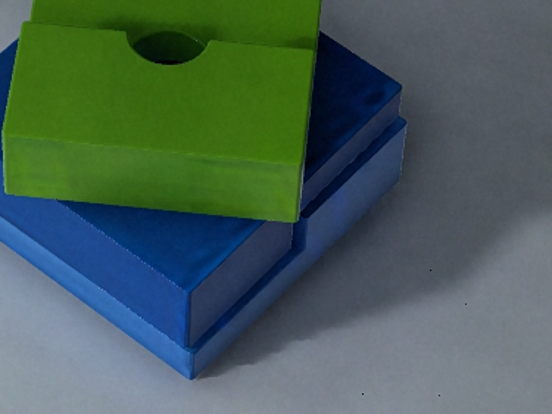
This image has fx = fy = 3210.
Input: depth of the light green block @ (x=134, y=151)
(in inches)
Output: The camera is 24.8 inches from the light green block @ (x=134, y=151).
Input: Report the depth value at pixel (x=142, y=383). (in inches)
Output: Close to 25.9 inches.
Input: what depth is pixel (x=190, y=146) at
(in inches)
Output: 24.8 inches, roughly.
Input: How far apart, point to point, are the light green block @ (x=134, y=151) and the blue square block @ (x=221, y=262)? (in inches)
Output: Around 1.1 inches.
Input: Is pixel (x=399, y=155) at less than 14 inches from the camera? Reply YES or NO.
Output: NO
Input: If I drew a straight line from pixel (x=100, y=234) to pixel (x=342, y=360), how long would it be? (in inches)
Output: The distance is about 2.3 inches.
Input: What depth does the camera see the blue square block @ (x=221, y=262) at? (in inches)
Output: The depth is 25.1 inches.
